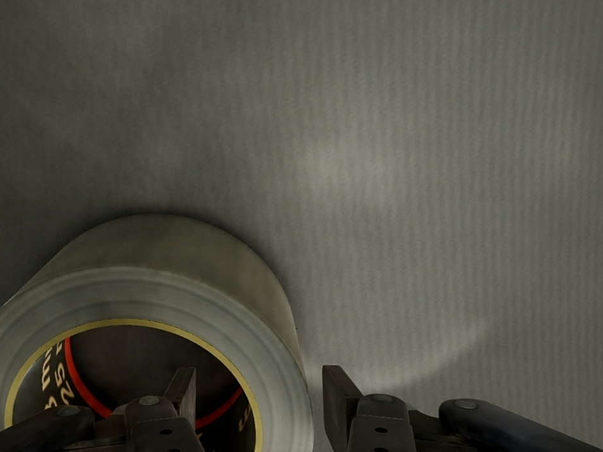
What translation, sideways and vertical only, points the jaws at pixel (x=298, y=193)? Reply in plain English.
1.6 centimeters right and 7.1 centimeters up, then it's aligned.
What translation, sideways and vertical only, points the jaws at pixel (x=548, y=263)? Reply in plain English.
12.0 centimeters right and 4.4 centimeters up, then it's aligned.
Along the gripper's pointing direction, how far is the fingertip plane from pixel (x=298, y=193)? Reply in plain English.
1.2 centimeters or so.
